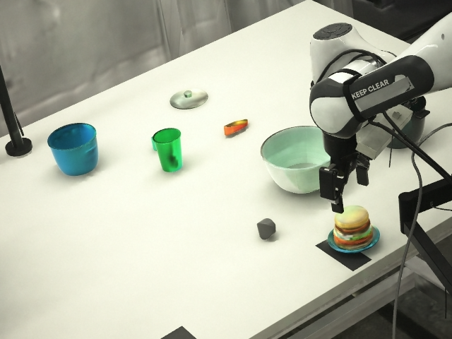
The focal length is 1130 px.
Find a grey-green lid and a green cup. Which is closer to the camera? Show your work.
Grey-green lid: at (185, 102), depth ≈ 264.6 cm
Green cup: at (171, 159), depth ≈ 240.2 cm
Compare the depths: 240.2 < 264.6
Closer to the camera: green cup
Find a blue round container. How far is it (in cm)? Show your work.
Position in the image: (72, 143)
Edges: (51, 151), (98, 147)
Apparent span = √((98 - 51)² + (151 - 147)²) = 47 px
Actual span ≈ 10.0 cm
Depth = focal length · actual span / apparent span = 1130 · 10.0 / 47 = 240.4 cm
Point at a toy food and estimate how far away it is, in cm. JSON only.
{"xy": [360, 230], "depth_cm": 208.6}
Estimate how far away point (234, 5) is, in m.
3.238
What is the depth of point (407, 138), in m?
1.749
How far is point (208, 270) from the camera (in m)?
2.126
